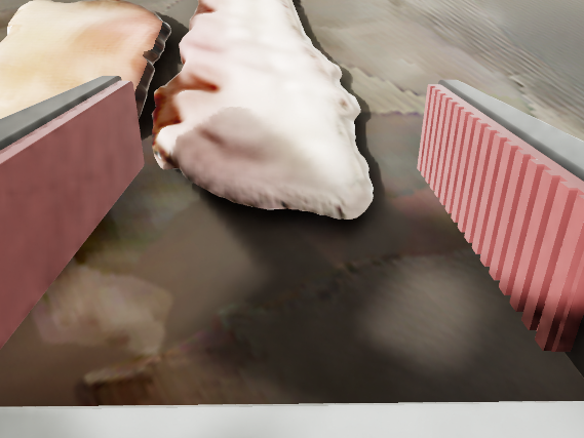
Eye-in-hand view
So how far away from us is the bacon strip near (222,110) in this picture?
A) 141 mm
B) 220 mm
A
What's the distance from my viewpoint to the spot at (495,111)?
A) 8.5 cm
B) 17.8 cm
A
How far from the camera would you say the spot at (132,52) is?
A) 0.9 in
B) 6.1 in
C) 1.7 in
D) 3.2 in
B
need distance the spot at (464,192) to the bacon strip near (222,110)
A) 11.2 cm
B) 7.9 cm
B
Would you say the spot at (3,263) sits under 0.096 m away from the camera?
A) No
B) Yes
B
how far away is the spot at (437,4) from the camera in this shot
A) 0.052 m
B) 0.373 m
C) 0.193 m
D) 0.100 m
C
